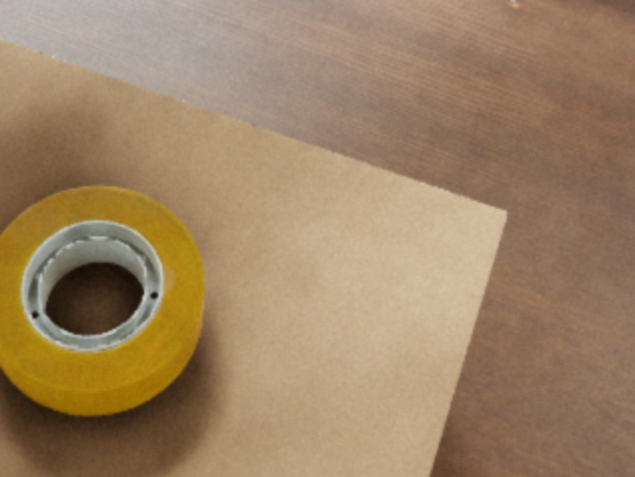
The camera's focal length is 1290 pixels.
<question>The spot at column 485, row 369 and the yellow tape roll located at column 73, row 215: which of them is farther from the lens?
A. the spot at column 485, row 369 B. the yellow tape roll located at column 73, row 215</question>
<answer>A. the spot at column 485, row 369</answer>
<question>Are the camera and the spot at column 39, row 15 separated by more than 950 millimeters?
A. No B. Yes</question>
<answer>A. No</answer>
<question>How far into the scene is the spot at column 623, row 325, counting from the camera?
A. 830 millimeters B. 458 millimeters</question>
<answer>B. 458 millimeters</answer>
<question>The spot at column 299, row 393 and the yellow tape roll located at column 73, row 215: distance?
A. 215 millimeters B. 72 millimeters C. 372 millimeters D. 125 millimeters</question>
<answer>B. 72 millimeters</answer>
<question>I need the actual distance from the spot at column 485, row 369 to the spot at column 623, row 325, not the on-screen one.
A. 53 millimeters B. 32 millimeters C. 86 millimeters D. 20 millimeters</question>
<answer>A. 53 millimeters</answer>
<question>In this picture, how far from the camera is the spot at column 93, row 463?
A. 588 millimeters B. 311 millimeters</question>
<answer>B. 311 millimeters</answer>
